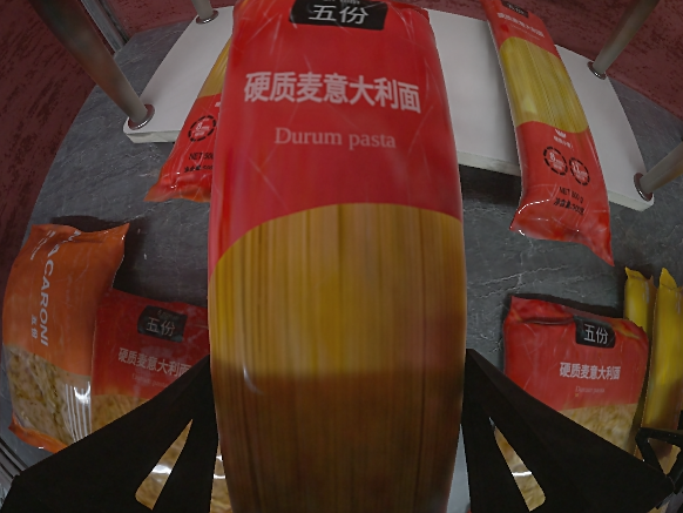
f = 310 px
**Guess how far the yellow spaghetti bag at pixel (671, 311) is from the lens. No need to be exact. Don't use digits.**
sixteen centimetres

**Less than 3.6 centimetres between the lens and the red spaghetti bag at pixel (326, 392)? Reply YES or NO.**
NO

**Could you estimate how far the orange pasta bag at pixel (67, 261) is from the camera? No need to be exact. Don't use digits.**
nineteen centimetres

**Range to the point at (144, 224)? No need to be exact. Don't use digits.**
twenty-five centimetres

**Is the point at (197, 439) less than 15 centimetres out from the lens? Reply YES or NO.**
YES

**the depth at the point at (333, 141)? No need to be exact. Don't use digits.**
eight centimetres

